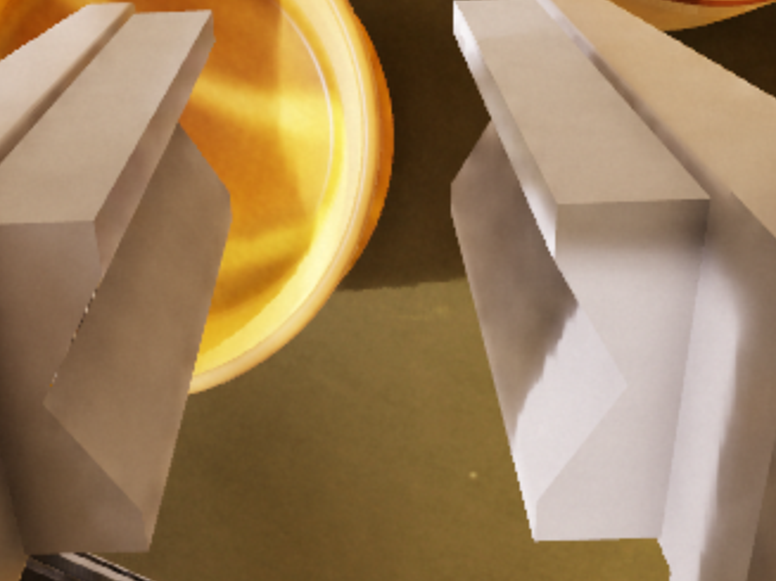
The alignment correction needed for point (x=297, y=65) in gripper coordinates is 0.008 meters to the left and 0.018 meters down.
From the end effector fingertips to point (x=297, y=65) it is 0.102 meters.
